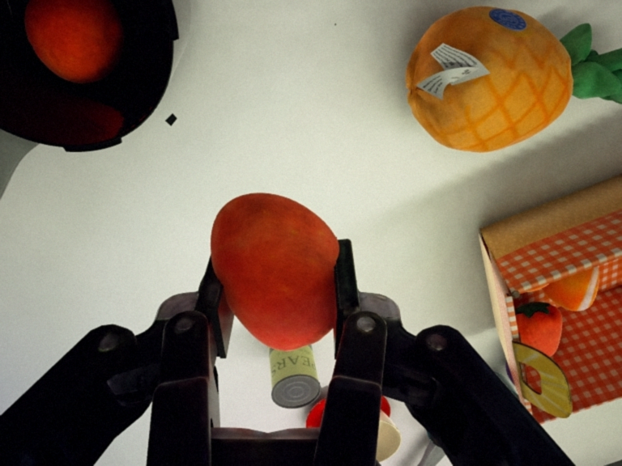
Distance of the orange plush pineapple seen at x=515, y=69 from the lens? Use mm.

Approx. 238 mm

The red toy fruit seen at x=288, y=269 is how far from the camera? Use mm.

Approx. 133 mm

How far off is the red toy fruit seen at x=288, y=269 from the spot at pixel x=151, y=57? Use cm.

Approx. 20.5 cm

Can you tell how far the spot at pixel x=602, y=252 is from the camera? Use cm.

Approx. 30.2 cm

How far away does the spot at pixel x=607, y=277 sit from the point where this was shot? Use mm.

Approx. 440 mm

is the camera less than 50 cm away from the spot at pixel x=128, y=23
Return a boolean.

True

